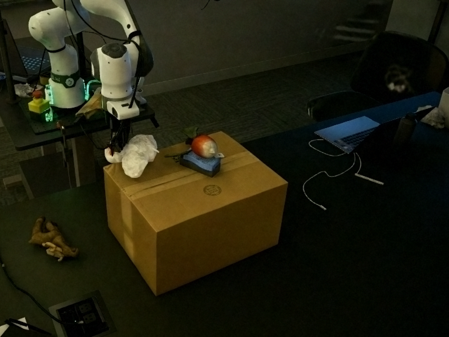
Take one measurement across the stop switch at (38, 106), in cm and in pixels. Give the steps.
Real size ≈ 12.9 cm
Opposite edges: (36, 90), (41, 122)
Apparent size = √((41 - 36)² + (122 - 90)²) = 32 px
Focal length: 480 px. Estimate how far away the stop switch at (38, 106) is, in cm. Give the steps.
Distance from the camera = focal length × real size / apparent size = 480 × 12.9 / 32 = 193.5 cm
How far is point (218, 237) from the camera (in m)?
1.434
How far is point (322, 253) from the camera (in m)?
1.579
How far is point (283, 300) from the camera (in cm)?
142.1
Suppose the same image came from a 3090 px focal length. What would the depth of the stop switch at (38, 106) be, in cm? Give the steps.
Distance from the camera = focal length × real size / apparent size = 3090 × 12.9 / 32 = 1245.7 cm
